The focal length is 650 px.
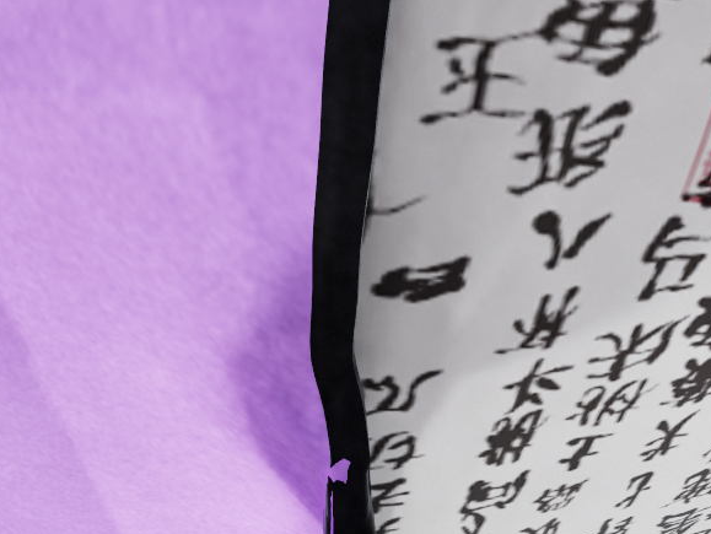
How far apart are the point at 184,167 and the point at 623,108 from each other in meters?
0.079

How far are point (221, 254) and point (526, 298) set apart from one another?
71 mm

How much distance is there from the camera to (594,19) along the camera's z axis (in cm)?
10.0

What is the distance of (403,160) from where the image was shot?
0.115m

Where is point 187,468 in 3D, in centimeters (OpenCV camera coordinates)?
(-3.8, 4.5, 13.8)

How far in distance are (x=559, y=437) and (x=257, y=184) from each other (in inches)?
4.80

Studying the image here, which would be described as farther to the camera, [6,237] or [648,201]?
[648,201]

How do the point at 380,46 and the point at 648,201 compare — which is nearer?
the point at 380,46

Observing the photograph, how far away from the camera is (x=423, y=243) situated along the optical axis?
126mm

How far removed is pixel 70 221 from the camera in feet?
0.315

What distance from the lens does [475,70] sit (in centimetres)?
10.5

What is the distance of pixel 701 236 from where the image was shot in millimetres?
130

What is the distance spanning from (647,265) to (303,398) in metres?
0.082

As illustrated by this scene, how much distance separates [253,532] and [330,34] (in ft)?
0.405

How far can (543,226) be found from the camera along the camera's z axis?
0.126 m

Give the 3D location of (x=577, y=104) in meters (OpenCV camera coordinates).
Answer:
(0.040, -0.030, 0.110)

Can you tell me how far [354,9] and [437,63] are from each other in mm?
38

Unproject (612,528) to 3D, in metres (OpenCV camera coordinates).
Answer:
(0.091, 0.094, 0.205)

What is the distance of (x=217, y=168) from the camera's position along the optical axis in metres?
0.085

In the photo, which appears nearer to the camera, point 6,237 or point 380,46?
point 380,46

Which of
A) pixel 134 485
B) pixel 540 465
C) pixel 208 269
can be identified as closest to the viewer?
pixel 208 269

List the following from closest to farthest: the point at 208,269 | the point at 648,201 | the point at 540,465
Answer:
the point at 208,269
the point at 648,201
the point at 540,465

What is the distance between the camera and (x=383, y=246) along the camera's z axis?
0.412ft
